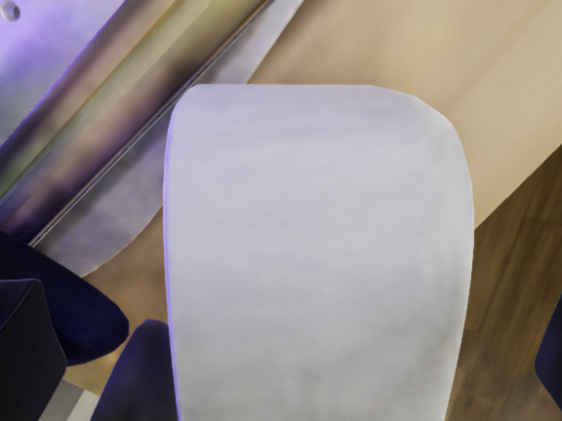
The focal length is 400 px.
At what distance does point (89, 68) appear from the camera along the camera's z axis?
0.357 feet

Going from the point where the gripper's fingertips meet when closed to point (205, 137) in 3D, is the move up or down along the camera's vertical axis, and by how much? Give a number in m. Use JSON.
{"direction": "up", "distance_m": 0.029}

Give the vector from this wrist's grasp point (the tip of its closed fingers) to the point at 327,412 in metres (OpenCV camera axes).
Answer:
(0.007, 0.031, 0.007)

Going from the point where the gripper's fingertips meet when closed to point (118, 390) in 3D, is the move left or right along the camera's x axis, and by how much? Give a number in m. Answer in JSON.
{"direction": "left", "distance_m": 0.040}

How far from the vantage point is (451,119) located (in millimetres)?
150

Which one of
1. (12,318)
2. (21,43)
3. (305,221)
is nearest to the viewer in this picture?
(12,318)

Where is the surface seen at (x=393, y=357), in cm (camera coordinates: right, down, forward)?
(2.4, 3.1, 8.4)

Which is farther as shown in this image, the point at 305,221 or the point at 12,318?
the point at 305,221

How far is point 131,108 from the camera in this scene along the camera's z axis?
11.3 centimetres

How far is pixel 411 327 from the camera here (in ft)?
0.269

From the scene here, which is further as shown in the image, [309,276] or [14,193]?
[14,193]

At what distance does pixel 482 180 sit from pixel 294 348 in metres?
0.116

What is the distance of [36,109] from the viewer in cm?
11.3

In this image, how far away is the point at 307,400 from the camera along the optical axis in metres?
0.087

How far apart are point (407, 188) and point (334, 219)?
0.61 inches

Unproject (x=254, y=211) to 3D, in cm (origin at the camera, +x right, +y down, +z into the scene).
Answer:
(-0.5, 0.0, 7.7)

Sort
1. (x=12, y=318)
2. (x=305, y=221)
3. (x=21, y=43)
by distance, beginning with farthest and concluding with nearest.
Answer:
1. (x=21, y=43)
2. (x=305, y=221)
3. (x=12, y=318)

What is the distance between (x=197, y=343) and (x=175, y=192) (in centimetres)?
3.1

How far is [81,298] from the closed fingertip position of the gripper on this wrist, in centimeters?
8.1

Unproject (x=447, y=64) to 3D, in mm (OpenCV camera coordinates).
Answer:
(59, -52, 143)

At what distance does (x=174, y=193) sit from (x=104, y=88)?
6.3cm

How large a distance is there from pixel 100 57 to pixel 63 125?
2.3 cm

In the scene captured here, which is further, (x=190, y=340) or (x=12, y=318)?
(x=190, y=340)

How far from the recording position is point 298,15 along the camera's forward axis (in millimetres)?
136

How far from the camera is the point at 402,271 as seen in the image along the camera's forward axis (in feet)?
0.259

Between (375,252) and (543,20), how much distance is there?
0.389ft

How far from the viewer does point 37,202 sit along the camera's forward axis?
0.123 m
